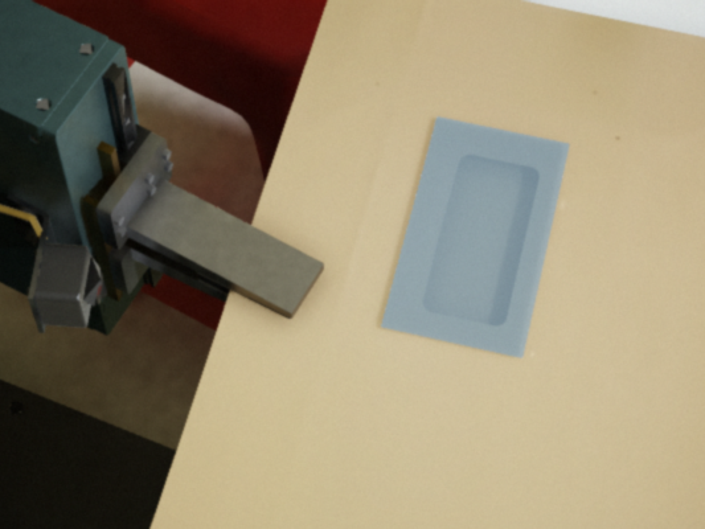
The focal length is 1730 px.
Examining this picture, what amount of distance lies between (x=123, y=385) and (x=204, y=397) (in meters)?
0.863

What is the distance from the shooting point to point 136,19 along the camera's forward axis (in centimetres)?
111.4

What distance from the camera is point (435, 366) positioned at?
62.3cm

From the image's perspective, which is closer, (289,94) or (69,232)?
(69,232)

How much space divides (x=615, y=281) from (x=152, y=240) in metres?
0.171

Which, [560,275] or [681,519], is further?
[560,275]

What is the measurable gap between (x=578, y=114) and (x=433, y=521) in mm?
179

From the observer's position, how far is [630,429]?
612 mm

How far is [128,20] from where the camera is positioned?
1.120 m

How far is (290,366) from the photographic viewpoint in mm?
623

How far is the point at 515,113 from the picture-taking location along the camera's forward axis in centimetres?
67.7

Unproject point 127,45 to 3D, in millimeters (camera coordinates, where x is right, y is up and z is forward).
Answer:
(-148, 145, 1143)

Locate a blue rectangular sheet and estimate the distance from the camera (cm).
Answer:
[466, 224], 64.9 cm

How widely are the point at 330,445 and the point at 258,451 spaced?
0.083 ft

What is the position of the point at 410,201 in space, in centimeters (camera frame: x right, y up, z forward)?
(2.2, 2.4, 65.7)

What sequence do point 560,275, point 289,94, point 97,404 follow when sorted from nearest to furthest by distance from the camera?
1. point 560,275
2. point 289,94
3. point 97,404

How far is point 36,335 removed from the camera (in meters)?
1.489

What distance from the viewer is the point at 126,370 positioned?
57.97 inches
